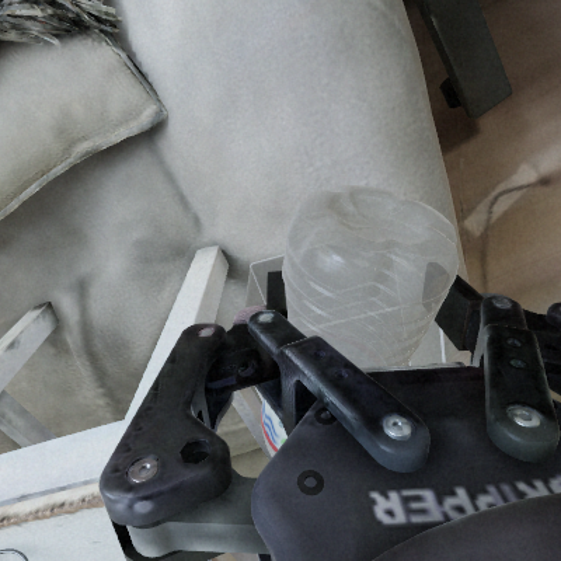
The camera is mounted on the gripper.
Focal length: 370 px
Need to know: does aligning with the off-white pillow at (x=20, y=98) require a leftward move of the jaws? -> Yes
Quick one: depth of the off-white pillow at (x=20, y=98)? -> 27.8 centimetres
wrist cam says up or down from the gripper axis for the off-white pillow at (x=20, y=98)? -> Up
